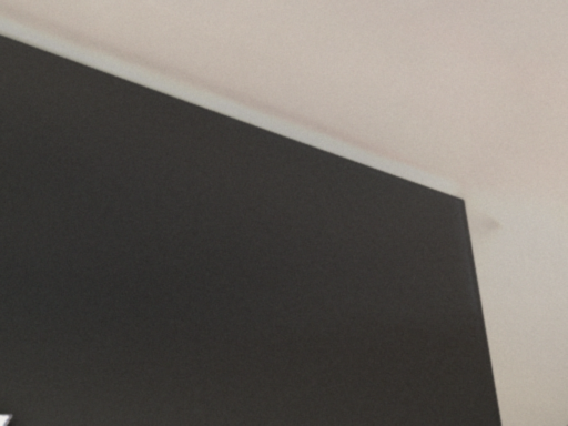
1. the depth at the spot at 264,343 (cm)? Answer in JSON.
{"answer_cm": 26.2}
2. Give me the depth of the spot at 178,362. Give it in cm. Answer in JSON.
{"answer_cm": 24.3}
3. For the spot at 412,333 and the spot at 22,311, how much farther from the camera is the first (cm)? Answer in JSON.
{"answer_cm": 6.0}
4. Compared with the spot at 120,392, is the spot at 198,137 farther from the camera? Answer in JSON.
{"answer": true}
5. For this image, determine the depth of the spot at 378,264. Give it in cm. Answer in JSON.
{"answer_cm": 31.9}
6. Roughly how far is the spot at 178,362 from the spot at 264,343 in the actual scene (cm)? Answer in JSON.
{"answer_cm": 3.8}
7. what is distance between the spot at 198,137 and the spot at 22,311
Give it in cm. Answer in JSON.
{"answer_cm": 13.9}
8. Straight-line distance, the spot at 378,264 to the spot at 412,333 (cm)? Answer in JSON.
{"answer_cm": 4.0}
